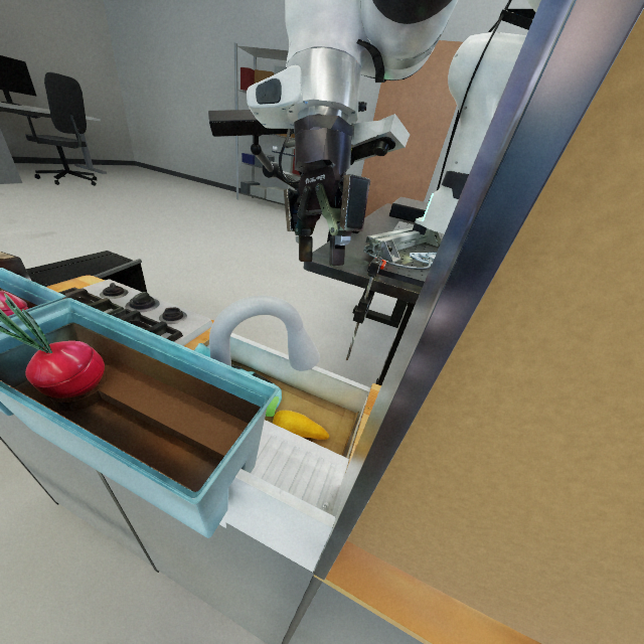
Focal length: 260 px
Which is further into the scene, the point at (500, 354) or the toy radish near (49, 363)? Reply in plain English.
The toy radish near (49, 363) is the more distant one.

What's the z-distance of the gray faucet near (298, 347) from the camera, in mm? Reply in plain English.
That's 298 millimeters.

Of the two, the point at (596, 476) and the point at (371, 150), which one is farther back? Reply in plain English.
The point at (371, 150) is the farther one.

